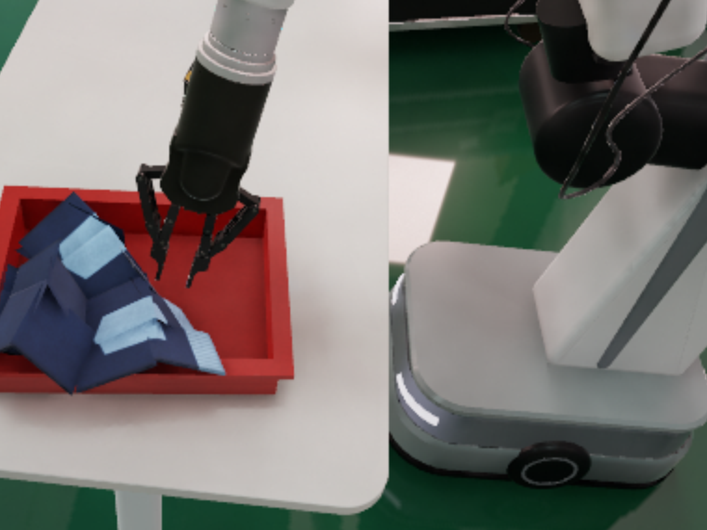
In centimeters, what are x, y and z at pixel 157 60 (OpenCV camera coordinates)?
(-31.6, -32.9, 135.4)

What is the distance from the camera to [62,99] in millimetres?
1255

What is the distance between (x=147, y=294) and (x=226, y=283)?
0.486 feet

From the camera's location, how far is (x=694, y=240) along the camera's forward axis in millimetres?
1426

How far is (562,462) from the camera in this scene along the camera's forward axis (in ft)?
5.580

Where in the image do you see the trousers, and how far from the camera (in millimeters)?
[106, 311], 934 millimeters

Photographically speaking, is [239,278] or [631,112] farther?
[631,112]

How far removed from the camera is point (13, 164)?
1150 millimetres

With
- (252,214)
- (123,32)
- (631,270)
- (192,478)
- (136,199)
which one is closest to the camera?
(252,214)

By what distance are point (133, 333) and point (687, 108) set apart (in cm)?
87.3

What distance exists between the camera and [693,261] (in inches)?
58.00

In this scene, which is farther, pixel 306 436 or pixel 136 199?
pixel 136 199

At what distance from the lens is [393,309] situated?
1.861 meters

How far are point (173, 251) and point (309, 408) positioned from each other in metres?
0.280

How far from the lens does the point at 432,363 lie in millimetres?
1655

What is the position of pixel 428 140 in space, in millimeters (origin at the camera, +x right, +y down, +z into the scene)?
(221, -368, 2504)

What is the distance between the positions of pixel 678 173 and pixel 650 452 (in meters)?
0.609

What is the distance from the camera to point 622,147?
127.8 cm
